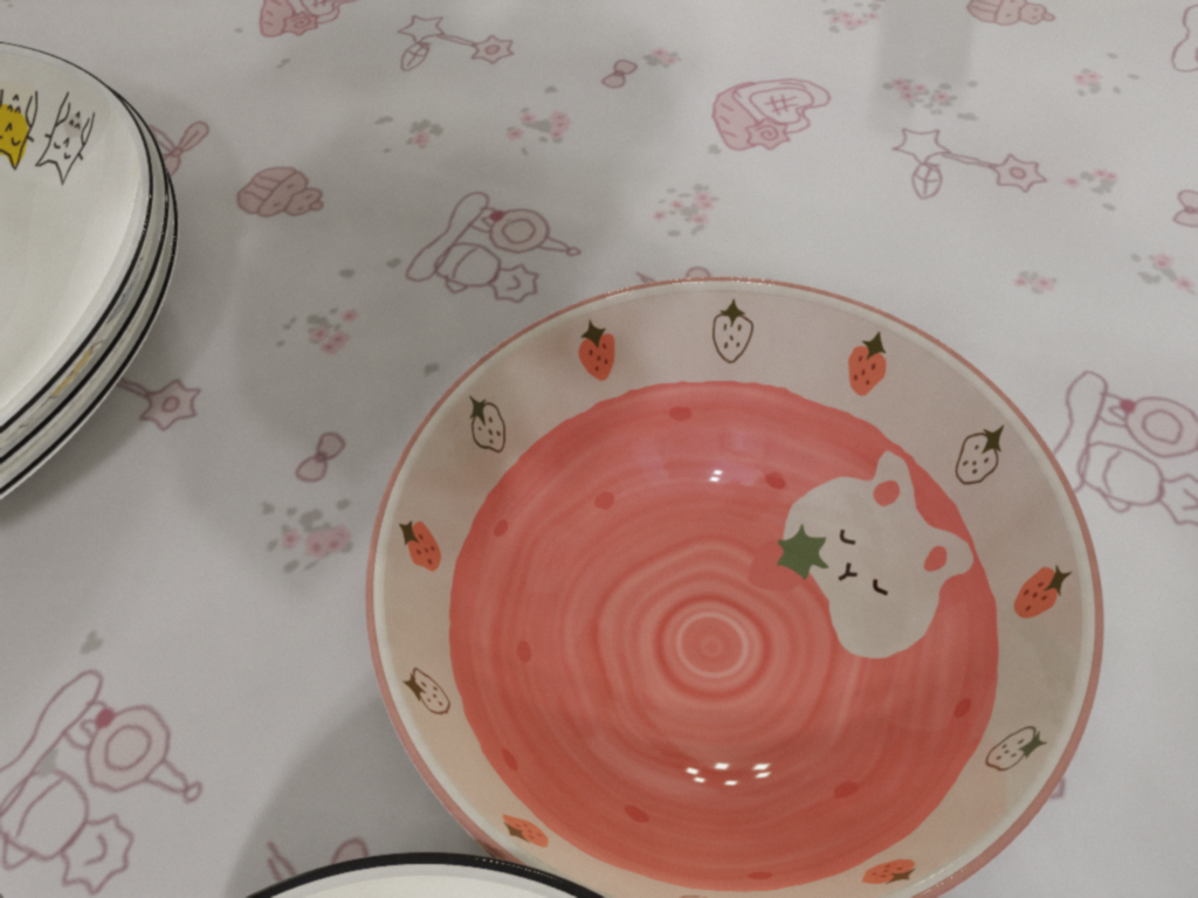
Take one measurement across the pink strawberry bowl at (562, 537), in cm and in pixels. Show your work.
Real span ≈ 12.5 cm
Edge pixels: (365, 586), (1101, 586)
Apparent span = 1101 - 365 = 736 px
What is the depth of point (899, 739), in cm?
18.2
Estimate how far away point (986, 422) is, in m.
0.178
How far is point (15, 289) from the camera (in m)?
0.276
